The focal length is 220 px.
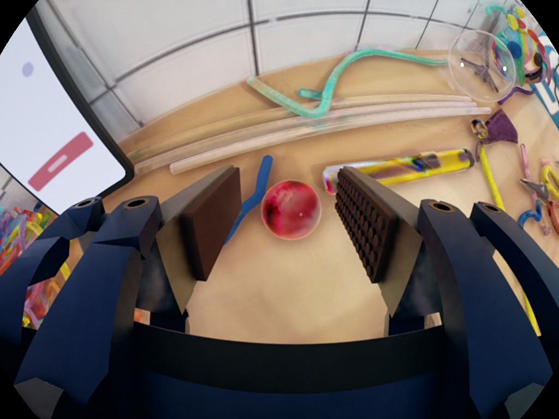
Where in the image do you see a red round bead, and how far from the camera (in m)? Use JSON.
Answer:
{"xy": [284, 201], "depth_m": 0.093}

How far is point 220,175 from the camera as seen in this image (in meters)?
0.08

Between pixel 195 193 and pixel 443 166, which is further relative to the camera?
pixel 443 166

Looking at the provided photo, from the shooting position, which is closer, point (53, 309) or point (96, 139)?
point (53, 309)

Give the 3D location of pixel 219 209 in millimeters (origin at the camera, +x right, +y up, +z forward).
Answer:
(-19, 0, 67)

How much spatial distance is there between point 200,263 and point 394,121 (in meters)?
0.15

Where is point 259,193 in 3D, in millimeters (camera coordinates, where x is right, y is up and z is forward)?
(-11, 8, 116)

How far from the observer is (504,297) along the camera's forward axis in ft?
0.04

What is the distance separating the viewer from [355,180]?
0.244ft

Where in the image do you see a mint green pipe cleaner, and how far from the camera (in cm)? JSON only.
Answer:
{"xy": [273, 95], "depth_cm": 13.0}

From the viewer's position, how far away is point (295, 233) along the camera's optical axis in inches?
3.79

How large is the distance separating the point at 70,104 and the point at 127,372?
130mm

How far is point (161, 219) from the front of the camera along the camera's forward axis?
42mm

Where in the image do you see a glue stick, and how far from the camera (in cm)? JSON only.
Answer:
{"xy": [135, 157], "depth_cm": 12.7}

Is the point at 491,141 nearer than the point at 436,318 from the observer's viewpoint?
No

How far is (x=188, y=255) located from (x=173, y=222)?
1.1cm

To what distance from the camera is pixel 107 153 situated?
4.01 inches

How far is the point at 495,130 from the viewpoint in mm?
136

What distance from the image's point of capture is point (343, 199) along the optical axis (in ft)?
0.29

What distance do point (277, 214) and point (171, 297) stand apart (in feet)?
0.19
